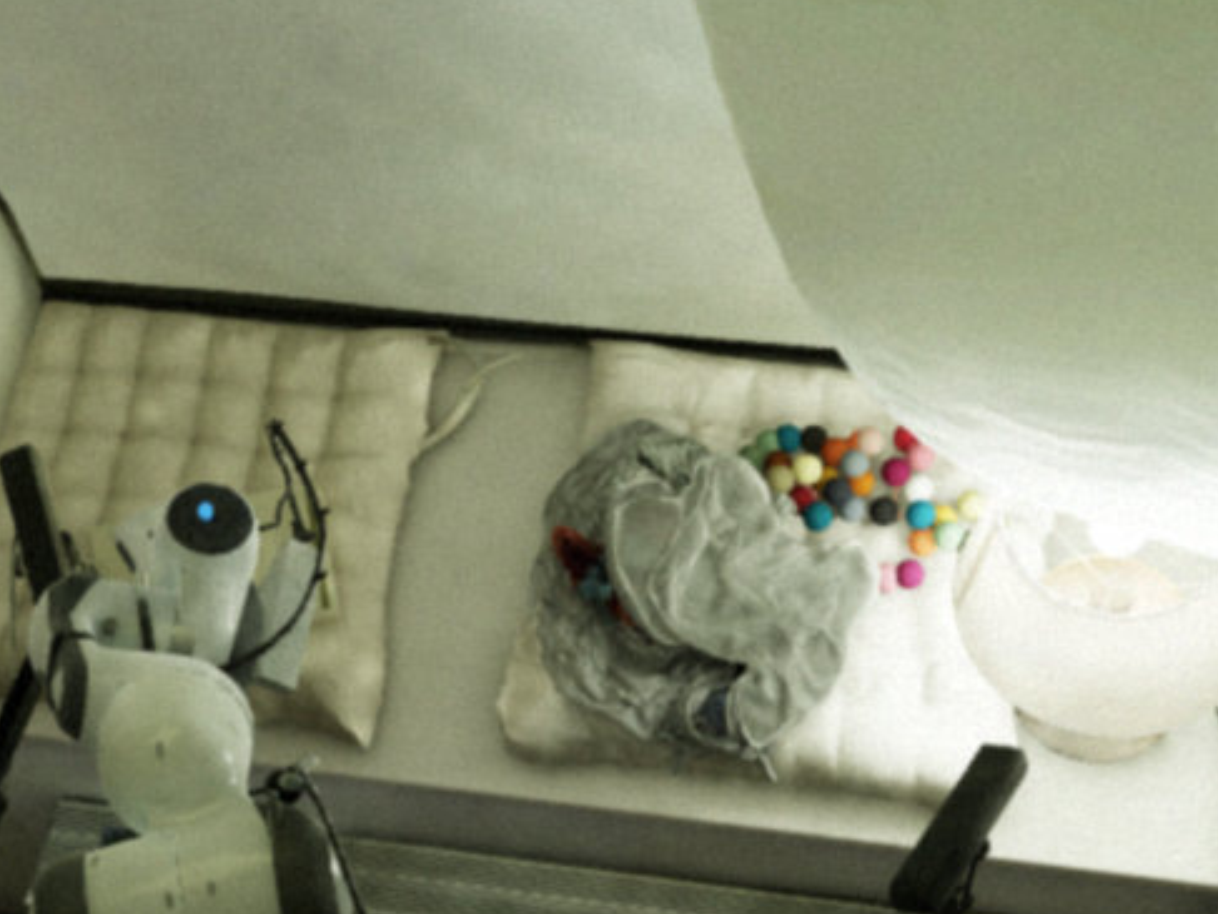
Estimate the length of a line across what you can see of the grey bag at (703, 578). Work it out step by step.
True size ≈ 24.9 cm
Edges: (607, 713), (769, 488)
Size in pixels = √((769 − 607)² + (713 − 488)²) = 277 px
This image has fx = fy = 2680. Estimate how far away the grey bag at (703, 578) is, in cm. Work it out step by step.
Depth = focal length × true size / size in pixels = 2680 × 24.9 / 277 = 240.9 cm
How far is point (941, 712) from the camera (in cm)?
241.1
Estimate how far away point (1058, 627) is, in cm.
213.3
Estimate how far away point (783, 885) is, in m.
2.639
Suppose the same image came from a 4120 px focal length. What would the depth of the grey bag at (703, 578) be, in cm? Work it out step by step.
Depth = focal length × true size / size in pixels = 4120 × 24.9 / 277 = 370.4 cm
